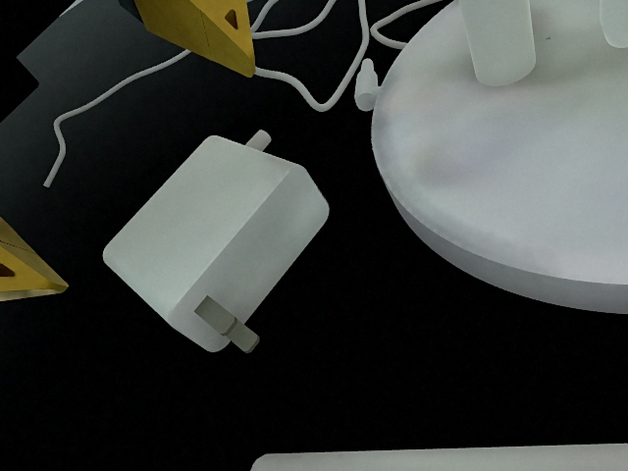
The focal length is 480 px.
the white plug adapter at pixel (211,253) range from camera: 146mm
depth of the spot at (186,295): 142mm
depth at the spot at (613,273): 105mm
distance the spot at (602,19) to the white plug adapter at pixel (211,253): 123mm
